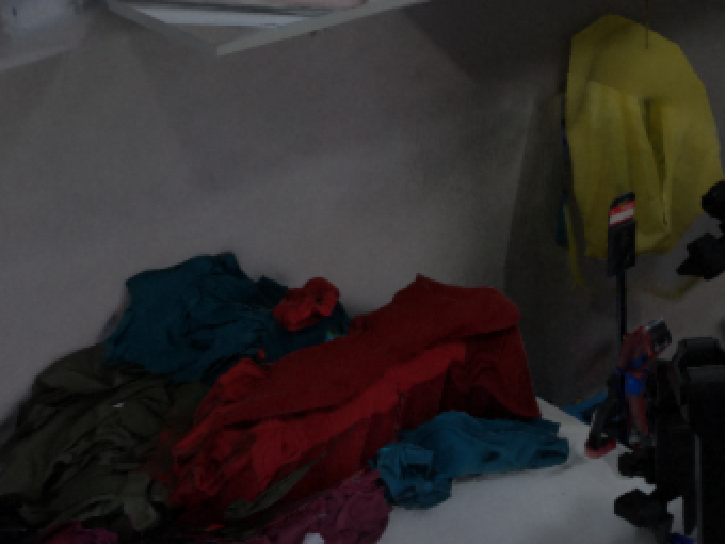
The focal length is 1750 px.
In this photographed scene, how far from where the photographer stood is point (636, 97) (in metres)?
3.08

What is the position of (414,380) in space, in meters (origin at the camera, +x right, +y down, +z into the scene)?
(0.079, 0.165, 2.655)

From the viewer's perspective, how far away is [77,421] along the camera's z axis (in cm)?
266.0

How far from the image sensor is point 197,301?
2.75m

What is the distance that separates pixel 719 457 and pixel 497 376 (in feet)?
2.18

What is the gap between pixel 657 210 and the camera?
3.10 meters

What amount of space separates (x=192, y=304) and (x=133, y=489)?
0.35m

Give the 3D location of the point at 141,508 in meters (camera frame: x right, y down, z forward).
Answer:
(-0.315, 0.337, 2.497)

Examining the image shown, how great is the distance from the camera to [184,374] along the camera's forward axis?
8.855 ft

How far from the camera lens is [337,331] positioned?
2740mm

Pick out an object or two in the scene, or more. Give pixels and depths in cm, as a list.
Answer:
- yellow sack (647, 135): 304.0 cm
- teal garment (482, 444): 265.6 cm

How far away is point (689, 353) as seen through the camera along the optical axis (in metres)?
2.17

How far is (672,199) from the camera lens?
308.6 cm
